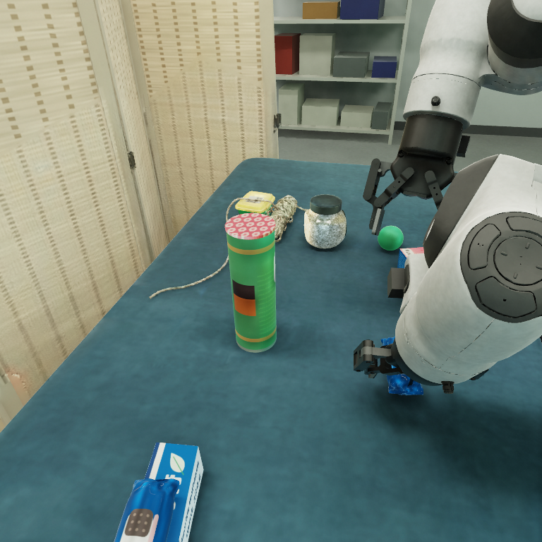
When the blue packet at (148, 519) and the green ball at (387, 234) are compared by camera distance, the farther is the green ball.
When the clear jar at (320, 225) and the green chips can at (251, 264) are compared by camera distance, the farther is the clear jar.
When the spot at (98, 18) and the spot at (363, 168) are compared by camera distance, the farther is the spot at (363, 168).
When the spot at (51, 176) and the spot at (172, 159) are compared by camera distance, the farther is the spot at (172, 159).
